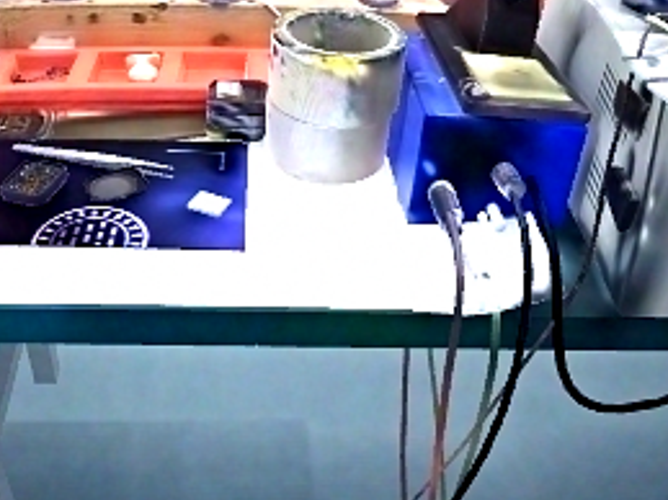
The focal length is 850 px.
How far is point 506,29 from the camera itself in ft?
1.895

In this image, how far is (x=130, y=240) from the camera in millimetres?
537

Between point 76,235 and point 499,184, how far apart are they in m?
0.278

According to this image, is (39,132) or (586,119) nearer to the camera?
(586,119)

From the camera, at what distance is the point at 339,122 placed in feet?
1.894

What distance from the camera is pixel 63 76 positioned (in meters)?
0.705

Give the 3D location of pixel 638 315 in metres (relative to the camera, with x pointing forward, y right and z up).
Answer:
(0.511, 0.192, -0.038)

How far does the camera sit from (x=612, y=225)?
52.4cm

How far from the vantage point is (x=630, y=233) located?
1.632 ft

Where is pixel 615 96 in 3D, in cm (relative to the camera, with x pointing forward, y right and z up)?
(52.2, 18.1, 10.1)

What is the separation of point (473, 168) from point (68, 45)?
15.26 inches

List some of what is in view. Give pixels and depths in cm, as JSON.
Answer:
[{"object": "orange narrow parts tray", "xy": [34, 91], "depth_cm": 64.9}, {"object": "dark blue work mat", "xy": [24, 225], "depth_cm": 54.2}]

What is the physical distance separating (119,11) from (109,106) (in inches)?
4.05

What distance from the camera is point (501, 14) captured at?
572 mm

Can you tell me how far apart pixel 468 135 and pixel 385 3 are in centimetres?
23.2

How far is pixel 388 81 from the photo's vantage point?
1.881ft
